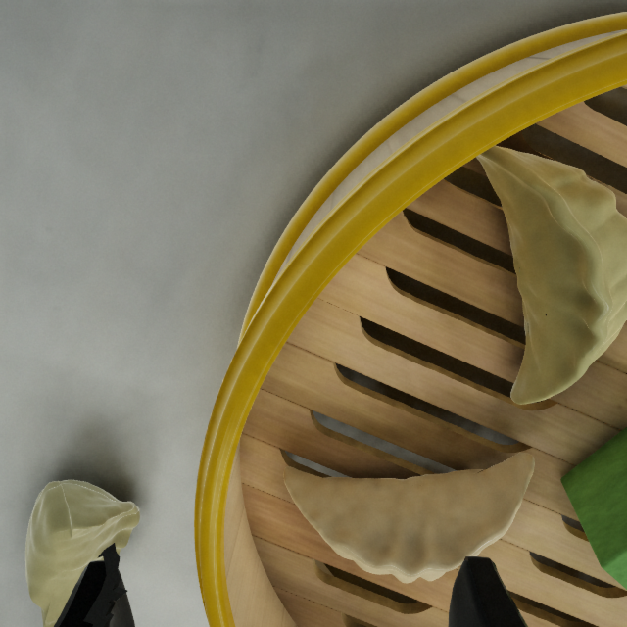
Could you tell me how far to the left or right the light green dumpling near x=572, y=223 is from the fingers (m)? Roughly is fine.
It's 0.05 m to the right.
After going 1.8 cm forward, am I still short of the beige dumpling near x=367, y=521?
yes
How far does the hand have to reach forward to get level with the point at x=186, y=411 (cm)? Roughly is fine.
9 cm in the pointing direction.
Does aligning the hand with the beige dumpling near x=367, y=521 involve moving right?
yes
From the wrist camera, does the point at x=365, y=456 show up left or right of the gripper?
Right for the point at x=365, y=456.
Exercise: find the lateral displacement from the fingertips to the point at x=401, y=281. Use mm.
Estimate: 27 mm to the right.
